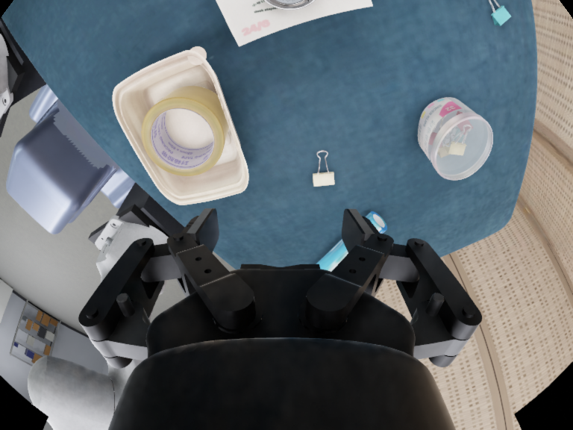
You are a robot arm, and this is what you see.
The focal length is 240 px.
Q1. How far away from the viewer does the cream binder clip at pixel <316, 181> sit? Use centimeters. Leave out the unit.
A1. 34.5

Q2. Which is at less depth: the spot at <58, 135> or the clear plastic round container at pixel <445, 107>?
A2. clear plastic round container at pixel <445, 107>

Q3. Does the spot at <261, 265> appear closer to the camera than the spot at <270, 306> in this picture?
A3. no

Q4. What distance separates the spot at <47, 151> from the camera? Use centimeters. Leave out the unit.
A4. 29.2

Q5. Can you estimate how far the cream binder clip at pixel <316, 181> is from the clear plastic round container at pixel <445, 107>? Use centimeters. Leave out the unit.
A5. 21.1

Q6. The spot at <282, 318>: less than 3 centimetres from camera?
A6. no

